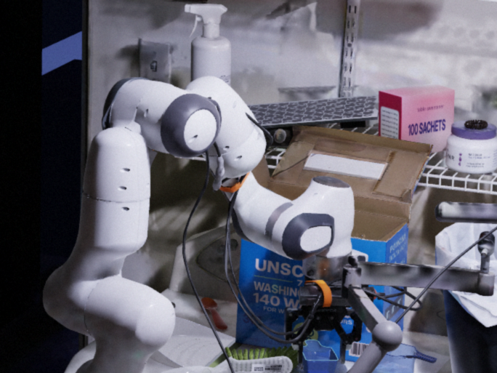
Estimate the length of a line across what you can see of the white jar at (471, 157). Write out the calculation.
True span ≈ 6.6 cm
Edge pixels: (470, 173), (473, 139)
Apparent span = √((473 - 470)² + (173 - 139)²) = 34 px
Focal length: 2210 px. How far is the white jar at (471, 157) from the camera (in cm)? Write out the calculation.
Depth = focal length · true span / apparent span = 2210 · 6.6 / 34 = 429.0 cm
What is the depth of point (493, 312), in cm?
386.6
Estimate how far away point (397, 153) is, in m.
4.31
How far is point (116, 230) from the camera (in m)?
3.56
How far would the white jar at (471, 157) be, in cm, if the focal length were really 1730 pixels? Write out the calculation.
Depth = focal length · true span / apparent span = 1730 · 6.6 / 34 = 335.8 cm
